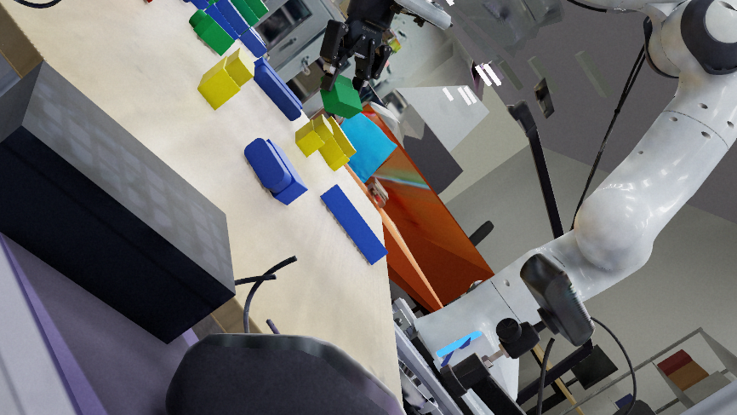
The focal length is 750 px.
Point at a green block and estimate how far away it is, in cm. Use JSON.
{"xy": [344, 94], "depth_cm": 120.0}
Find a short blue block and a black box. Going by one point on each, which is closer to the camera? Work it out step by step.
Short blue block: at (288, 179), depth ≈ 81.7 cm
Black box: at (29, 146), depth ≈ 29.3 cm
Comparison: 29.3 < 81.7
Closer: black box
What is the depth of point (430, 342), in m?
1.170
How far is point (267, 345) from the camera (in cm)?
31.8
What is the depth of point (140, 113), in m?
0.595
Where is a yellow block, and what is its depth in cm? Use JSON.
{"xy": [222, 75], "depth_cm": 83.6}
